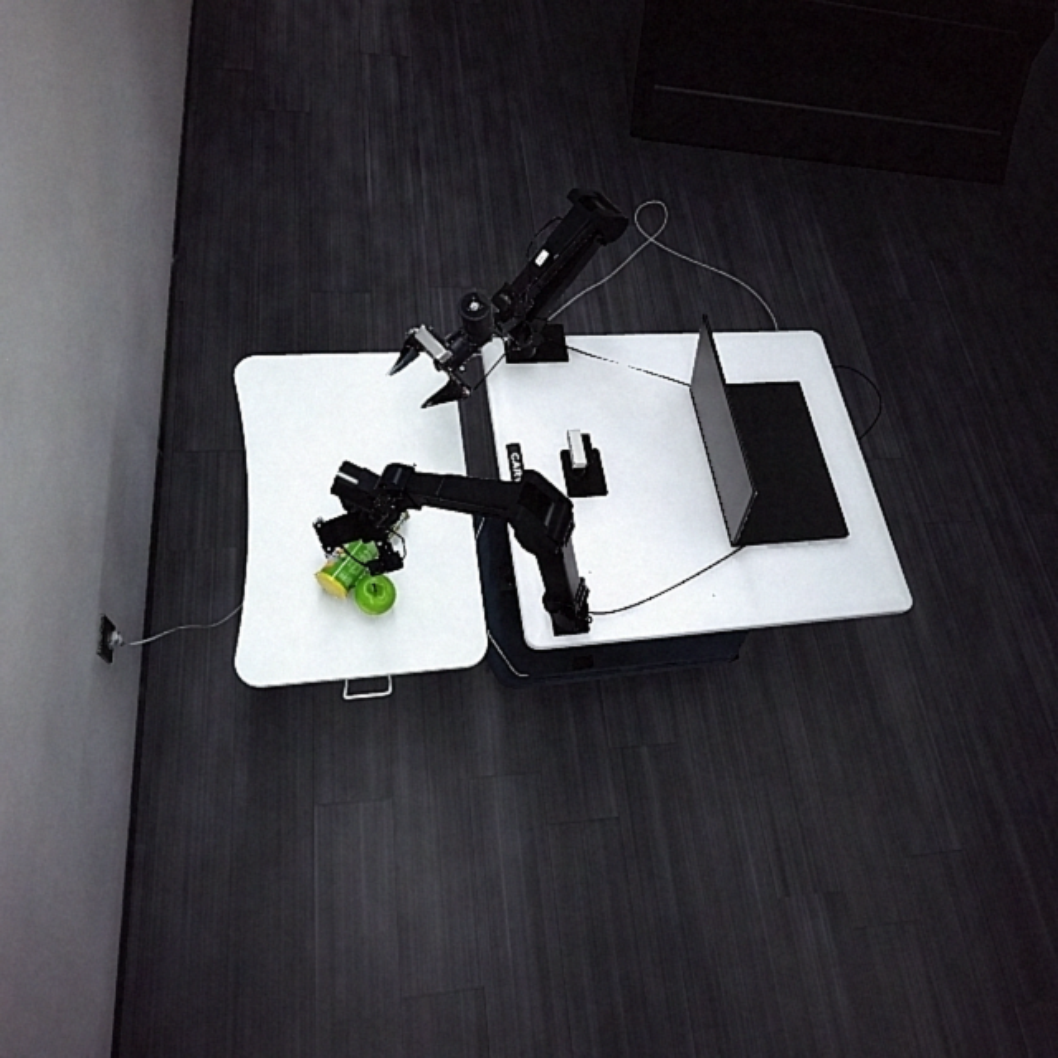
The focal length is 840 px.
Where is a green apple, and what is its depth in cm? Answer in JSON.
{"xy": [384, 594], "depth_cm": 154.8}
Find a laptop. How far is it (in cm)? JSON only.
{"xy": [787, 460], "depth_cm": 177.2}
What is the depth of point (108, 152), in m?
1.960
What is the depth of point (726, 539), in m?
1.692
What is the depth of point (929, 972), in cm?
213.2
